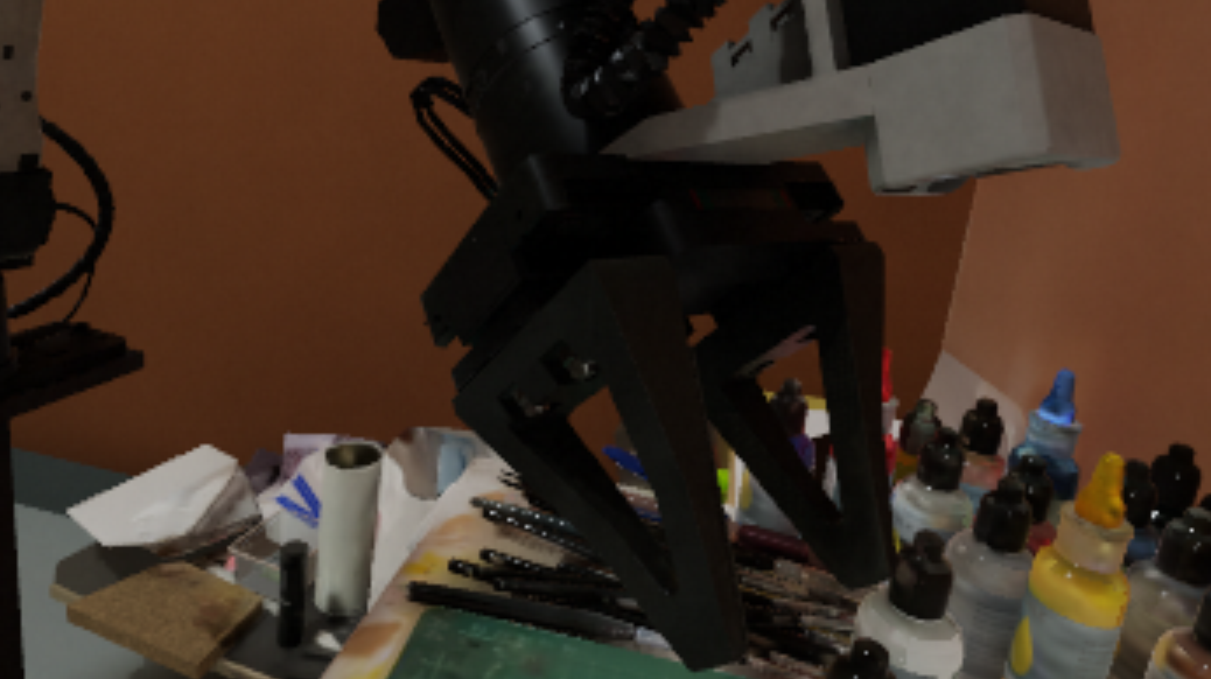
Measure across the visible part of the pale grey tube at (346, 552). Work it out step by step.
Physical span ≈ 21.7 cm
Opposite edges: (343, 615), (354, 441)
Apparent span = sqrt((354 - 343)^2 + (615 - 441)^2) = 174 px
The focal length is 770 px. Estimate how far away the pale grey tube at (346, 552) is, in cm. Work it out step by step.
Depth = focal length * physical span / apparent span = 770 * 21.7 / 174 = 96.0 cm
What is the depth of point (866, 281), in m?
0.191
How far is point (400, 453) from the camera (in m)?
1.042
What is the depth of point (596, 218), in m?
0.164
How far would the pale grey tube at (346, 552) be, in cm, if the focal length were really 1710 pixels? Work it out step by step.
Depth = focal length * physical span / apparent span = 1710 * 21.7 / 174 = 213.3 cm
